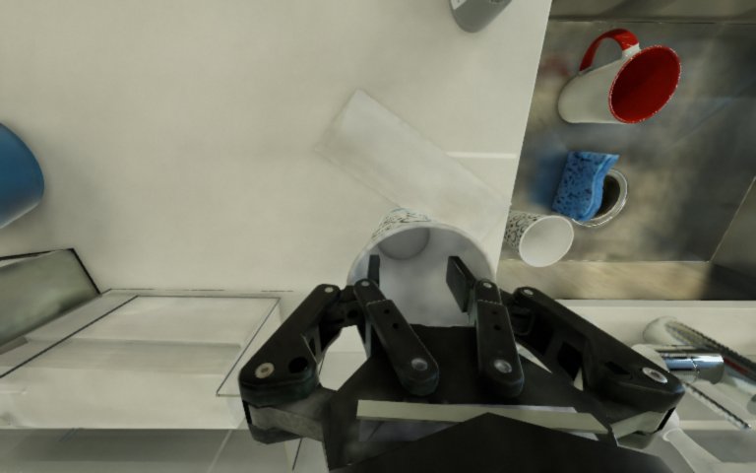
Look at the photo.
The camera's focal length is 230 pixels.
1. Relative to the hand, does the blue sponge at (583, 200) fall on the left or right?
right
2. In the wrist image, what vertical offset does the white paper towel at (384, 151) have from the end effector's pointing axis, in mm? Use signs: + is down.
-80
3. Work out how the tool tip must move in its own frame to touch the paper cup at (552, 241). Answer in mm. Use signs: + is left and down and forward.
[-281, 68, 226]
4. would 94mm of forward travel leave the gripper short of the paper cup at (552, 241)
Yes
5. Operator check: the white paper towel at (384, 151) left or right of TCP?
left
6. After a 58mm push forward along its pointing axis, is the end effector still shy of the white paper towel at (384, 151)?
Yes
